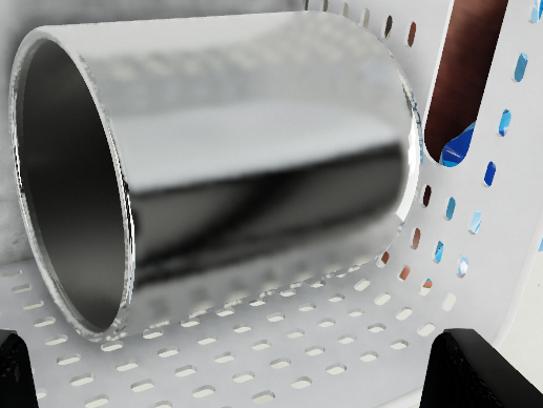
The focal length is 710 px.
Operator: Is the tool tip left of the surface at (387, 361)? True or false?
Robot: true
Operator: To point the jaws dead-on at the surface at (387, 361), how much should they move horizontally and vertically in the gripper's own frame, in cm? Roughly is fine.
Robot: right: 4 / down: 5
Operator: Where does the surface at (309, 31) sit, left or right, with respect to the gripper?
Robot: right
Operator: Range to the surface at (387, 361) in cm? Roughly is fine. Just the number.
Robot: 17
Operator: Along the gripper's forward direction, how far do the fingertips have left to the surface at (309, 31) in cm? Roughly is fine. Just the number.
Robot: 9
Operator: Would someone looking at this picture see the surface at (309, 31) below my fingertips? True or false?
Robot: false
